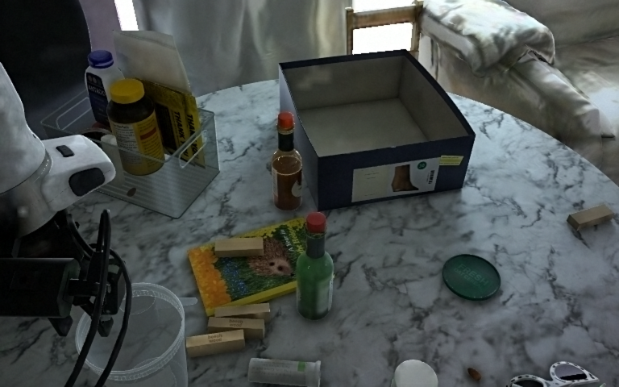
How far does the camera sit from the dark box located at (408,135)?
1. 107 centimeters 2. 61 centimeters
1
the depth at the clear case located at (150,178)?
1. 44 centimeters 2. 84 centimeters 3. 23 centimeters 4. 160 centimeters
2
What distance is the wooden block located at (603,214) from the camera at?
1. 42 centimeters 2. 400 centimeters 3. 88 centimeters 4. 188 centimeters
3
